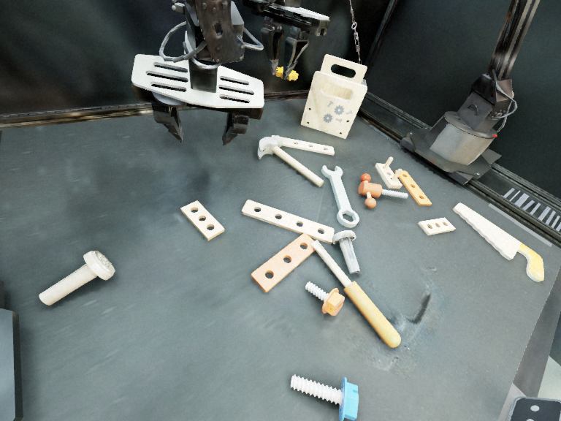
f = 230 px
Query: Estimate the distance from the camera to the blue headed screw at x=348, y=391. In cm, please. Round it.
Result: Roughly 21 centimeters.
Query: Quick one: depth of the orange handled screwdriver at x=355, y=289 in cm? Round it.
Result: Roughly 29 centimeters.
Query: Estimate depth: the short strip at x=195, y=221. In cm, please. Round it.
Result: Roughly 33 centimeters.
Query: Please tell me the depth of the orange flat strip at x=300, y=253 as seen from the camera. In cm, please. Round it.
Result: Roughly 33 centimeters.
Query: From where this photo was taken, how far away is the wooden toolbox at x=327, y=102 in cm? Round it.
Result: Roughly 56 centimeters.
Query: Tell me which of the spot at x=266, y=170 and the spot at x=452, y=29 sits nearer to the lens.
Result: The spot at x=266, y=170.
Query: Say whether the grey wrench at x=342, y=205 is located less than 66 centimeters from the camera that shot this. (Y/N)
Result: Y.
